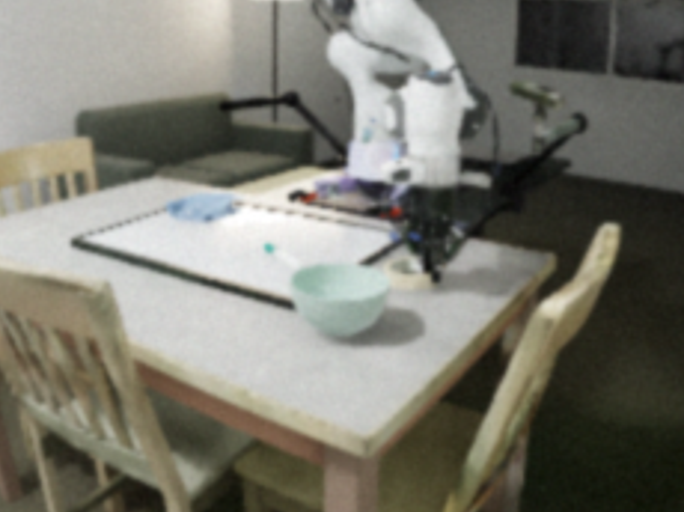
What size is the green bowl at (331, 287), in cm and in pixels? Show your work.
Actual size: about 13.4 cm
Edge pixels: (291, 299), (385, 299)
Apparent size = 385 - 291 = 94 px
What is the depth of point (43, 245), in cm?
132.2
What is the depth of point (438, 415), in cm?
129.6
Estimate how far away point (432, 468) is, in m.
1.126
